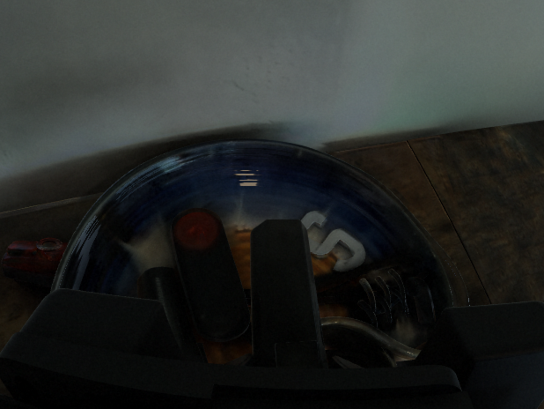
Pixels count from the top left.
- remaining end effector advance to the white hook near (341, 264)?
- I'd say 132 mm.
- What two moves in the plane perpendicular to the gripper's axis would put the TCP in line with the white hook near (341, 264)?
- It's 36 mm right and 43 mm down in the gripper's frame.
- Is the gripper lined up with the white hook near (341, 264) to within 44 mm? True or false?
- False.
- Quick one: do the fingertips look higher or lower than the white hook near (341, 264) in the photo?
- The fingertips are lower in the photo.
